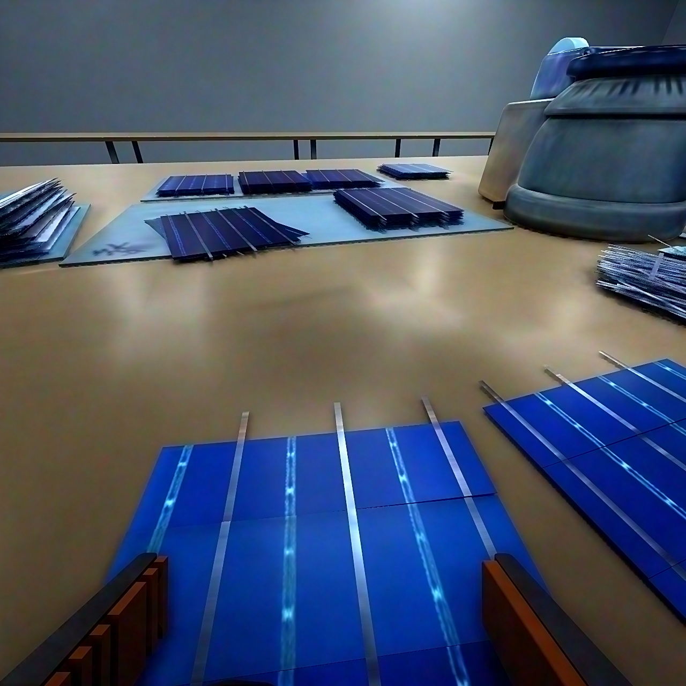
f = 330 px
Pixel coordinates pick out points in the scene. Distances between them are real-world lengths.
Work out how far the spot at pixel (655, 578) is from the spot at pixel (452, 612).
Roughly 5.4 centimetres.
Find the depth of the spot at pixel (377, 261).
Roughly 28.0 centimetres.
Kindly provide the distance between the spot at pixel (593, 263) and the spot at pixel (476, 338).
Roughly 17.9 centimetres.
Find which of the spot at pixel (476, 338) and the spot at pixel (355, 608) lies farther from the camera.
The spot at pixel (476, 338).
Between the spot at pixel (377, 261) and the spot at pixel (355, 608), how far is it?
Roughly 24.1 centimetres.
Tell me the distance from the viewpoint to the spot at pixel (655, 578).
Roughly 8.4 centimetres.
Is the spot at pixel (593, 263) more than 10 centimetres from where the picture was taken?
Yep.
